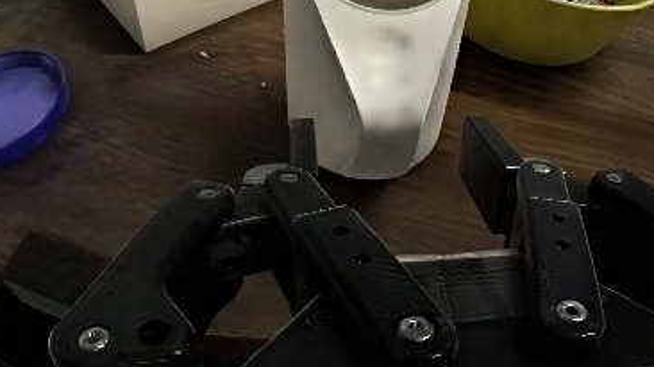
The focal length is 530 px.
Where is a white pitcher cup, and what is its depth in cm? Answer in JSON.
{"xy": [386, 18], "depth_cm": 18.3}
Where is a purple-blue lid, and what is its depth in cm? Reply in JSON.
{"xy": [9, 92], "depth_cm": 30.2}
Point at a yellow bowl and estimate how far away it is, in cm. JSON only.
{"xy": [499, 20], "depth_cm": 28.7}
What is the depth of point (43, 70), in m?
0.32
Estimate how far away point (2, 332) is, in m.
1.24
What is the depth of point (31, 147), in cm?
26.6
